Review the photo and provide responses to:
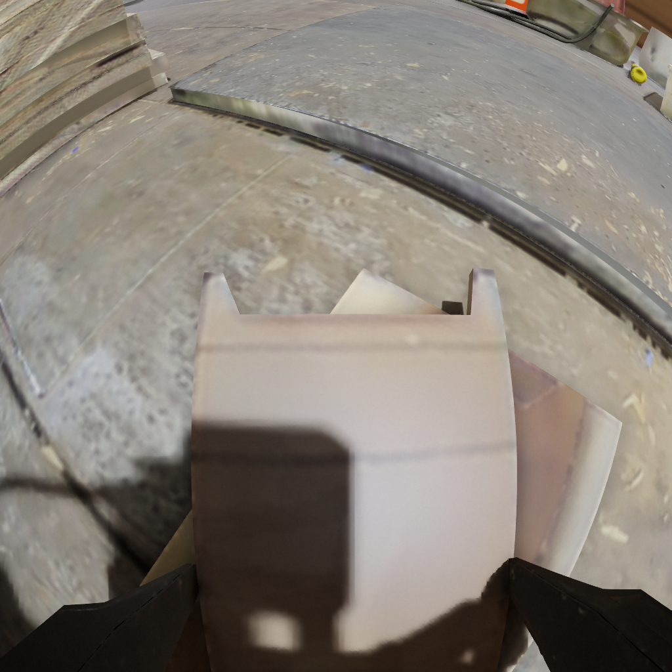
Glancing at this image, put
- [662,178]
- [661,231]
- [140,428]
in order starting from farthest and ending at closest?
[662,178], [661,231], [140,428]

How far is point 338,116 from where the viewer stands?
14.3 cm

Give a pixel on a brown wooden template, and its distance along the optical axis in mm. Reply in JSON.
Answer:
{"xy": [363, 494], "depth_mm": 69}

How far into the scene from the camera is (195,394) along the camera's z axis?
3.08 inches

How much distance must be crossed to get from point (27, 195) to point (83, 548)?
0.221 m

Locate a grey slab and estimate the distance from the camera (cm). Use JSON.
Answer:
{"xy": [533, 104], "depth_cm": 16.6}

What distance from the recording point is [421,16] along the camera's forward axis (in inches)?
10.14

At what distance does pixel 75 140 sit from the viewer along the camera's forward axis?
17.4 centimetres

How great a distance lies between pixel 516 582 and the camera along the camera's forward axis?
5.5cm

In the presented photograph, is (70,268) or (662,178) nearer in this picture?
(70,268)

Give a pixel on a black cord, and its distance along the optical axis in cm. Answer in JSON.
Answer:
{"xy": [528, 25], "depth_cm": 34.2}

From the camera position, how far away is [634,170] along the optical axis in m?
0.144

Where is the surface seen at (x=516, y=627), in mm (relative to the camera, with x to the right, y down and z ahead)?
(49, 80, 60)

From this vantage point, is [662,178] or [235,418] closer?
[235,418]

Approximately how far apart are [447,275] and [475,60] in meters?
0.224

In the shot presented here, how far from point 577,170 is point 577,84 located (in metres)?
0.190

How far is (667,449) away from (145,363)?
0.674 ft

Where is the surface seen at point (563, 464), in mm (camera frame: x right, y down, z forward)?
(66, 37, 79)

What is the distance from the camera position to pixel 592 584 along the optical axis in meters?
0.071

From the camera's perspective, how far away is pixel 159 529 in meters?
0.082
